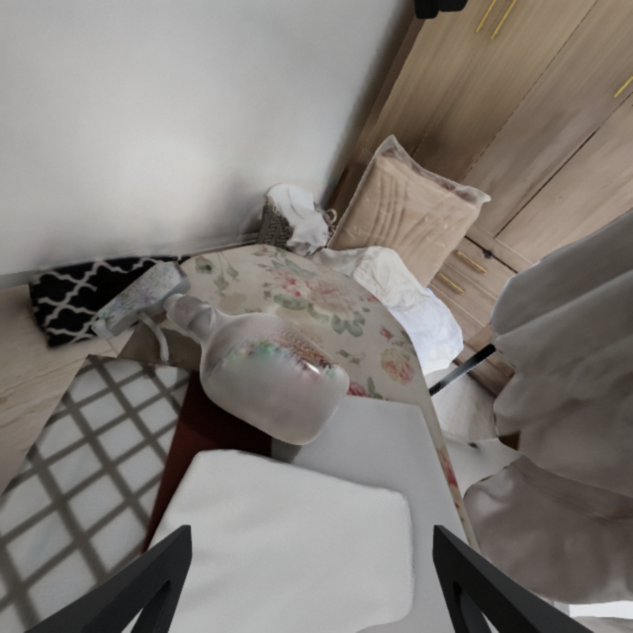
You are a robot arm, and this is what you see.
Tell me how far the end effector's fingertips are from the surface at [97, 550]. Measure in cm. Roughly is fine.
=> 15 cm
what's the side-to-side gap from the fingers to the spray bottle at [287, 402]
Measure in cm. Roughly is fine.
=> Left 2 cm
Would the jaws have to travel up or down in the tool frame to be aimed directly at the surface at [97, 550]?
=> Down
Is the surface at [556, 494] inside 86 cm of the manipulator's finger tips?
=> Yes
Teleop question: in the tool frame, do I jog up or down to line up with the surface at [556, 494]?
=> Down
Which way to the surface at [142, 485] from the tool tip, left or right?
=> Left
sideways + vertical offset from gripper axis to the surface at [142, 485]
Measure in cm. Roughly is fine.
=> Left 12 cm, down 4 cm
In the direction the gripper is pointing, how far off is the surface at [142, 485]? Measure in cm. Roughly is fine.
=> 8 cm
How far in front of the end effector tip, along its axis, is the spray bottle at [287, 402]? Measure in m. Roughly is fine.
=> 0.10 m
